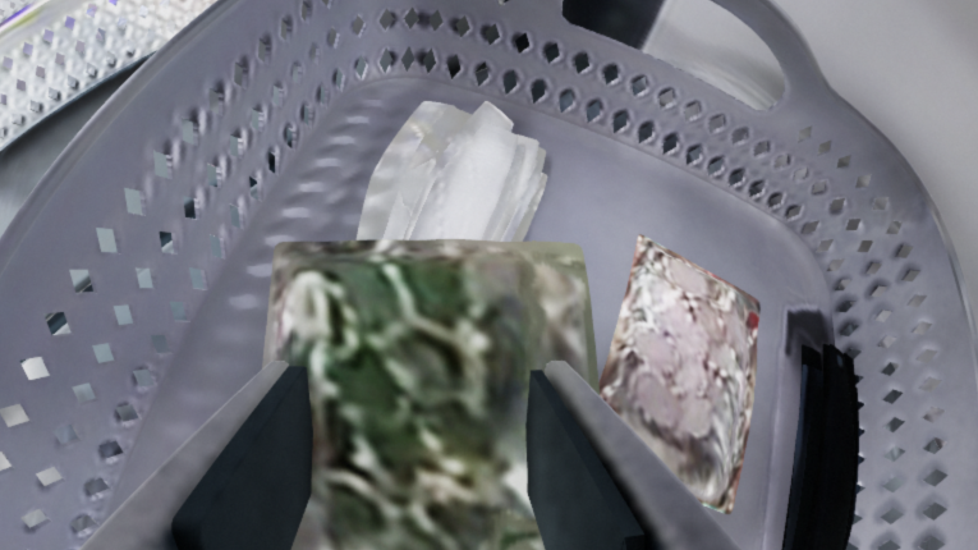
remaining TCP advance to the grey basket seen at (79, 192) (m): 0.008
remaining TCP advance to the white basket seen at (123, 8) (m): 0.122
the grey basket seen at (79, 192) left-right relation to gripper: left
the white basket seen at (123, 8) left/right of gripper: left
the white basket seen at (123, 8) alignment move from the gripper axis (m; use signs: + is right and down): [-0.146, -0.148]
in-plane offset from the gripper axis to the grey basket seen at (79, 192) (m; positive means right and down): [-0.069, -0.044]
